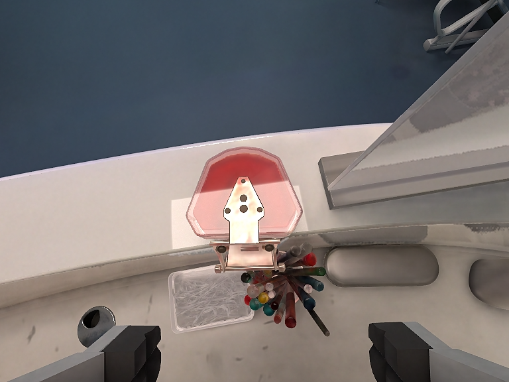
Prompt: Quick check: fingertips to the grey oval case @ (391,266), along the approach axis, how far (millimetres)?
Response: 294 mm.

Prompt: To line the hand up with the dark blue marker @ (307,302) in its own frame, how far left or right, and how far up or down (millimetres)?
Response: 47 mm to the right; 57 mm down.

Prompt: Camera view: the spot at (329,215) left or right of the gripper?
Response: Right.

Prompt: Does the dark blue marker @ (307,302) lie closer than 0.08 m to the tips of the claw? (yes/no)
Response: No.

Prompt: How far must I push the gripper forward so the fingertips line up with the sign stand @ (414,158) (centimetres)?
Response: 7.3 cm.

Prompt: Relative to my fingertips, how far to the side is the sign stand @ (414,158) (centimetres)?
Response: 9.9 cm to the right.

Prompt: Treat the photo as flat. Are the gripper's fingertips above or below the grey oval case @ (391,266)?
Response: Below.

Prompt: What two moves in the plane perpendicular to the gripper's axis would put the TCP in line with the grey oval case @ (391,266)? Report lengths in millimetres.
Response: 199 mm to the right; 53 mm down.

